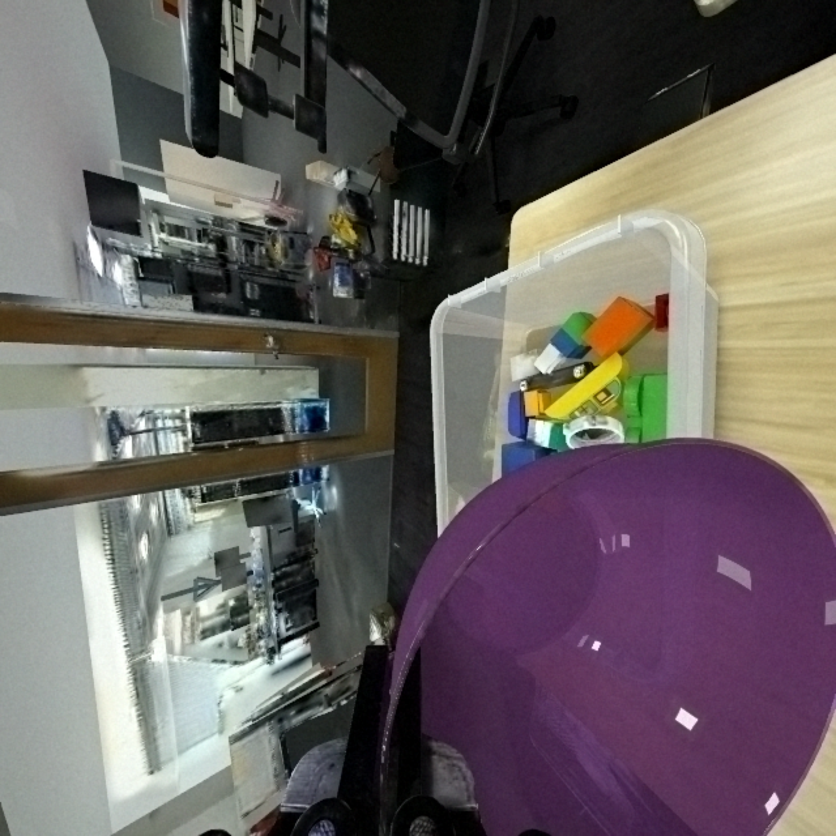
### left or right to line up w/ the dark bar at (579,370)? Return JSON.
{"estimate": "right"}

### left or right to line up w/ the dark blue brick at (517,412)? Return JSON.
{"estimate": "right"}

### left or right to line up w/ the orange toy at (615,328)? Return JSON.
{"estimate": "right"}

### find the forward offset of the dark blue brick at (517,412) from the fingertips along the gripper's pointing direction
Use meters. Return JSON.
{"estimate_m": 0.314}

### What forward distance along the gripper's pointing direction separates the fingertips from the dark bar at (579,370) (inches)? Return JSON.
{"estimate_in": 9.5}

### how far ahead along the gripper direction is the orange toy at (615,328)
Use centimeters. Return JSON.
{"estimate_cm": 20.8}

